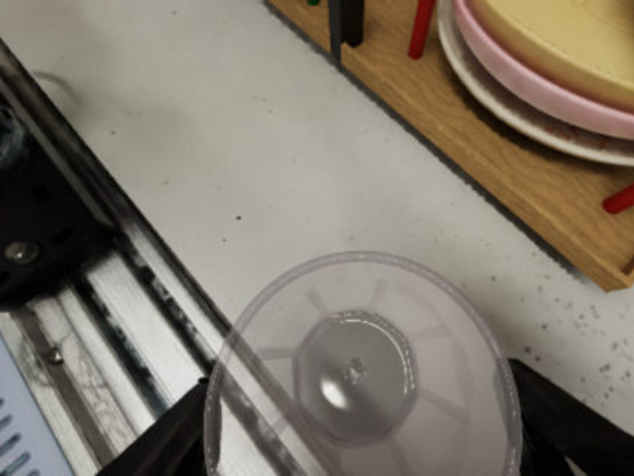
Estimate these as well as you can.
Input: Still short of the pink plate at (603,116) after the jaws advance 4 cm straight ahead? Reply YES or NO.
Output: YES
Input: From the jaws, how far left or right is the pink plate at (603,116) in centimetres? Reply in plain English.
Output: Maybe 11 cm to the right.
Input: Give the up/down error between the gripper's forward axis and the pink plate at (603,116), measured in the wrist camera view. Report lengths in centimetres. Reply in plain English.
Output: You need 8 cm up.
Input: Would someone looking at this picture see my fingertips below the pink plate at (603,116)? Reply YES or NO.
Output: YES.
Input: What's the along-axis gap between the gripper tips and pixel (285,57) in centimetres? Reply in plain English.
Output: Close to 22 cm.
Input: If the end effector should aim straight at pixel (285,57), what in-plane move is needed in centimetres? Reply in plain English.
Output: Shift it 5 cm to the left and 11 cm up.
